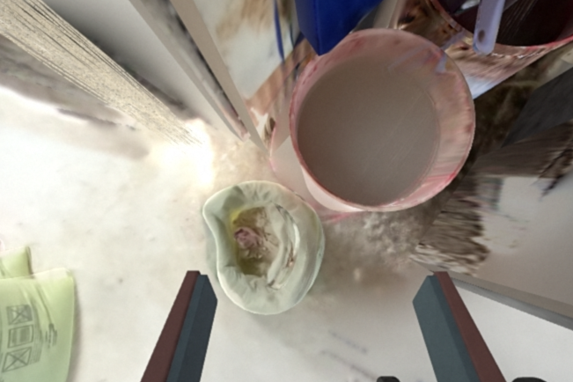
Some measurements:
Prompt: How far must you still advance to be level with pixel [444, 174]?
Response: 31.5 cm

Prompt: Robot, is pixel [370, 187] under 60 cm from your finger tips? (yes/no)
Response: yes

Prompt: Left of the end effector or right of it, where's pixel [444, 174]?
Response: right

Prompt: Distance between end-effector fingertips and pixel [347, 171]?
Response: 43.4 cm

